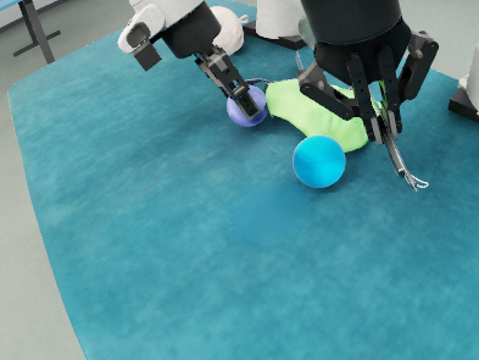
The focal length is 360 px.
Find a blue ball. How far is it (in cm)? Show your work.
Position in the image: (319, 156)
Edge pixels: (318, 134), (318, 187)
Size in pixels = 187 - 134 = 53 px
Real size ≈ 6.1 cm
Distance = focal length · real size / size in pixels = 360 · 6.1 / 53 = 41.4 cm
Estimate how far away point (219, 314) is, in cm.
31.9
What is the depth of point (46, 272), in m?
1.168
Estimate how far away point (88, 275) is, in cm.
36.3
